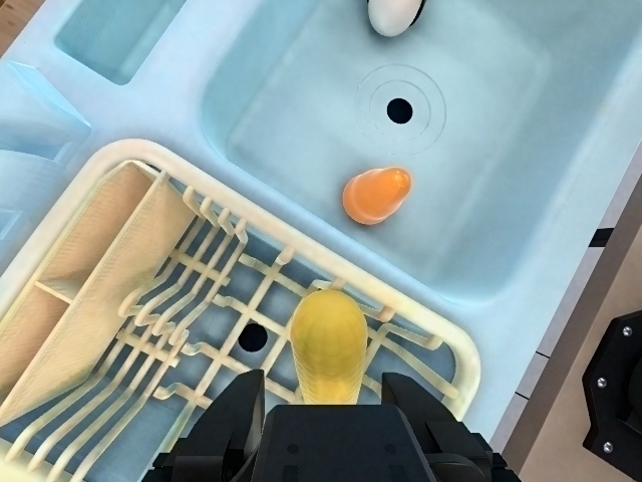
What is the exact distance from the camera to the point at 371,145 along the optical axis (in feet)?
0.638

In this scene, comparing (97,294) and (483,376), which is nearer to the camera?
(97,294)

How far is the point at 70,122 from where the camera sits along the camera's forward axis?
10.7 cm

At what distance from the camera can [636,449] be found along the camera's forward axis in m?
0.262

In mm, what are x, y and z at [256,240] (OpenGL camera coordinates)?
(-39, 0, -175)

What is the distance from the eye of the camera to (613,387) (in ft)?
0.855

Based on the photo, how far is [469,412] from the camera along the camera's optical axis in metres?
0.136

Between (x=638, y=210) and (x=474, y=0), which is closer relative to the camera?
(x=474, y=0)

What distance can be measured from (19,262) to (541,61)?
315 mm

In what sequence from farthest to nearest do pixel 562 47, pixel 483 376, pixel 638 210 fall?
pixel 638 210, pixel 562 47, pixel 483 376

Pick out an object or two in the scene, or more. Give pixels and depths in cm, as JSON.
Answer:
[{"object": "orange carrot toy", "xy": [364, 202], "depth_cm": 16.0}, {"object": "yellow dish rack", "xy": [96, 233], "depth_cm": 11.9}]

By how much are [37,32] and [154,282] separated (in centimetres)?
11.1

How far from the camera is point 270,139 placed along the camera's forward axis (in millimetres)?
185

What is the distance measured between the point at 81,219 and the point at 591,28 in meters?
0.292

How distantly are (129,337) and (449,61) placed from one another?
257mm

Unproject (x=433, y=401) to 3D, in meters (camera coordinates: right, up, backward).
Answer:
(0.038, -0.054, -0.100)

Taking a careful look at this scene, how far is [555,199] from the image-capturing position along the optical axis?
5.83 inches

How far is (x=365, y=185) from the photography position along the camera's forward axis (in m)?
0.156
